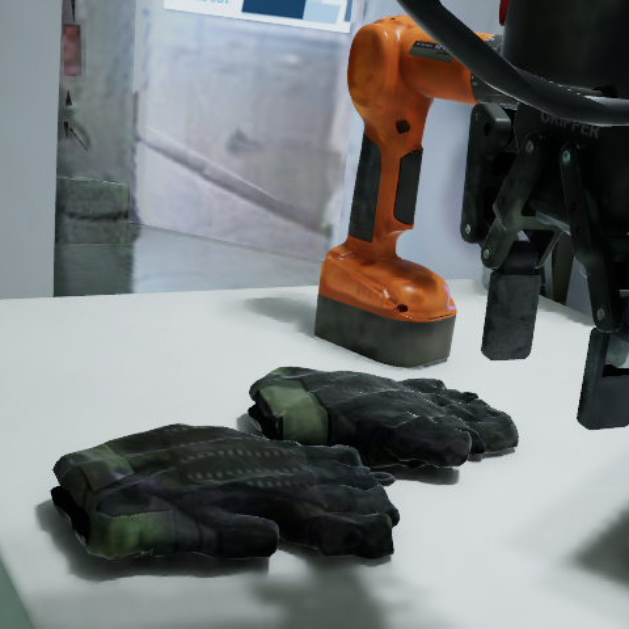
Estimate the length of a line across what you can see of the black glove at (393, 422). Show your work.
Real size ≈ 17.1 cm
Endpoints: (247, 409), (518, 434)
Size in the image = sqrt((518 - 247)^2 + (434 - 409)^2) = 272 px
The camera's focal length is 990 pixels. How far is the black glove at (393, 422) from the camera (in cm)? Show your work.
Distance from the camera = focal length * real size / size in the image = 990 * 17.1 / 272 = 62.2 cm
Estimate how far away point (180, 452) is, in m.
0.503
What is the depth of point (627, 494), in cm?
59.2
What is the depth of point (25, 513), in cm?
48.6
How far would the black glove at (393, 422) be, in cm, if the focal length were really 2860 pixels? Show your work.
Distance from the camera = focal length * real size / size in the image = 2860 * 17.1 / 272 = 179.8 cm
